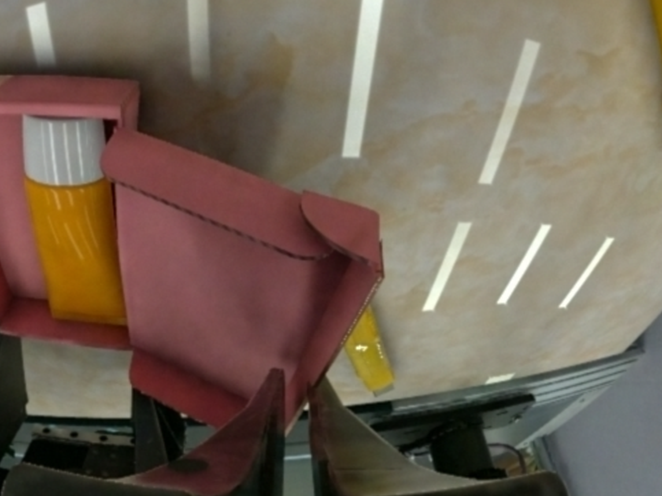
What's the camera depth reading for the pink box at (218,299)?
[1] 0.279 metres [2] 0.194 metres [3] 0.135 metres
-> [3] 0.135 metres
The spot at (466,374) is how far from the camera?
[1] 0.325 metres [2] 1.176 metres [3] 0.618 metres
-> [1] 0.325 metres
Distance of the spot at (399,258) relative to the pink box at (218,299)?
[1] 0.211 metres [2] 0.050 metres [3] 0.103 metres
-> [3] 0.103 metres
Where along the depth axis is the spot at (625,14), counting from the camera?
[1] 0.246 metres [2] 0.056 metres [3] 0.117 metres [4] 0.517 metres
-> [3] 0.117 metres
